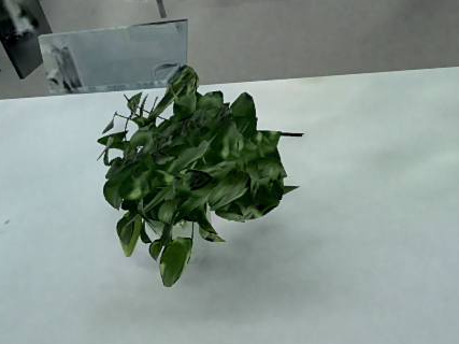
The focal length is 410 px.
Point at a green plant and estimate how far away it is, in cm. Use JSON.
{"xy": [191, 177], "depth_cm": 53.6}
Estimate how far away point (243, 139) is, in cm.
59.0
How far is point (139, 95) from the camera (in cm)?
66.6
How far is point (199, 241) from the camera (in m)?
0.72
